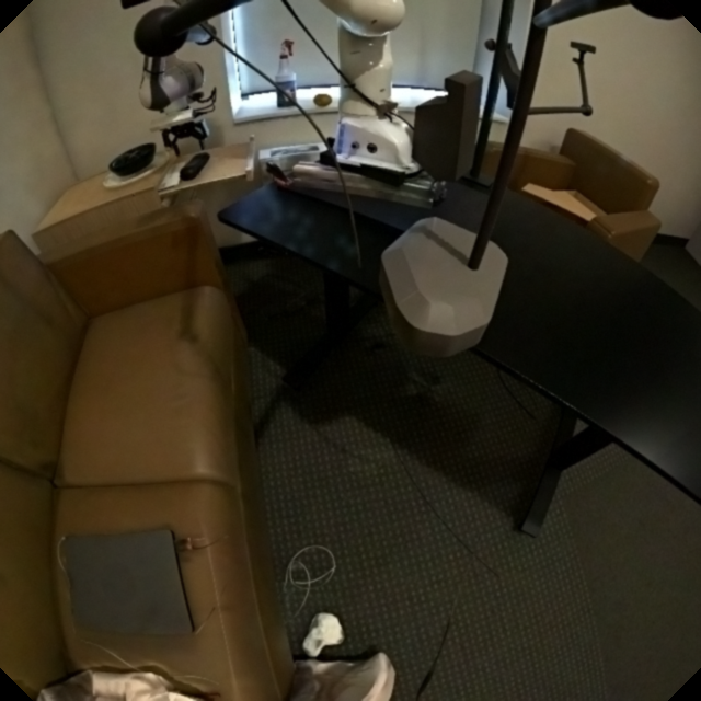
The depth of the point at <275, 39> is 1.013 m.
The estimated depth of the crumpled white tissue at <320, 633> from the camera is 0.704 m.
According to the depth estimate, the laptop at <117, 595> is 0.399 m from the camera.
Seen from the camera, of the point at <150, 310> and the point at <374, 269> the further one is the point at <150, 310>.
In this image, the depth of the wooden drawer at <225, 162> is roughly 0.923 m.
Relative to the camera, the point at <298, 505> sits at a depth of 0.979 m.
